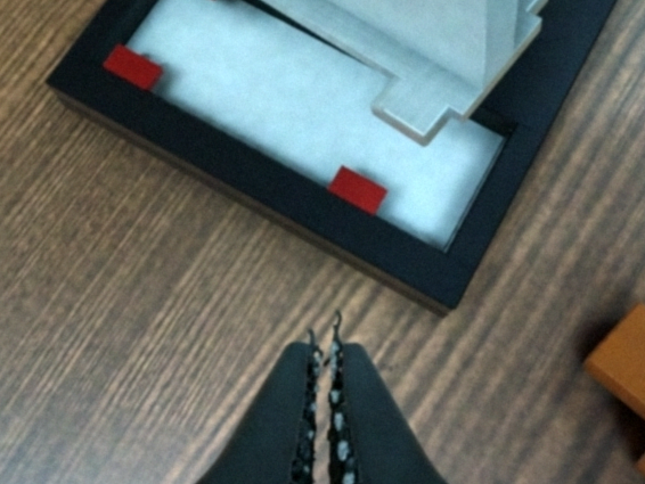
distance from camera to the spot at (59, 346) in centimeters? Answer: approx. 22.3 centimetres
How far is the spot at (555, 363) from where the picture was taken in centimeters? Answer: approx. 22.4 centimetres
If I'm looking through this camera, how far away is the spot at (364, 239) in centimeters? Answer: approx. 21.2 centimetres
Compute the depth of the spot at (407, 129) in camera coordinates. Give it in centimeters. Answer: approx. 15.8 centimetres
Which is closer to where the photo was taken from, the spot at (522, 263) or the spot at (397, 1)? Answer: the spot at (397, 1)
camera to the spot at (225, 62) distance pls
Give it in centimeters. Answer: approx. 24.0 centimetres
